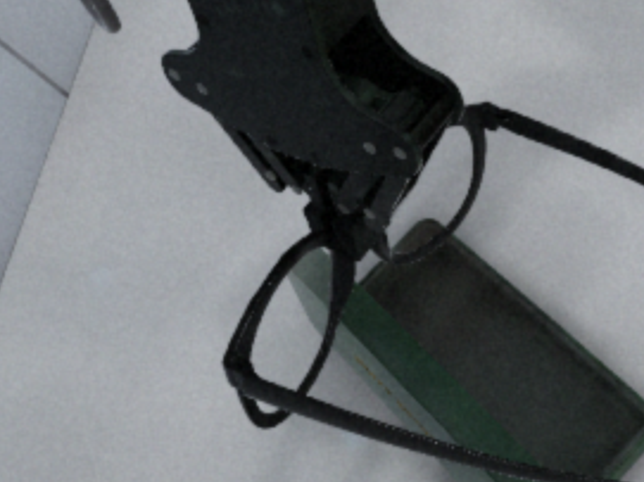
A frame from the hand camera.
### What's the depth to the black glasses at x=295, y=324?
Around 31.3 cm.

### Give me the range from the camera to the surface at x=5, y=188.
Around 63.4 cm.

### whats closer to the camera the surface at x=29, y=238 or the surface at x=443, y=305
The surface at x=443, y=305.

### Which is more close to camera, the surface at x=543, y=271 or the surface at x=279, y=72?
The surface at x=279, y=72.

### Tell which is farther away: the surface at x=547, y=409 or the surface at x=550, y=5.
The surface at x=550, y=5.

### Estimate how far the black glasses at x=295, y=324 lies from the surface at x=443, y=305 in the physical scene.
Around 17.9 cm.

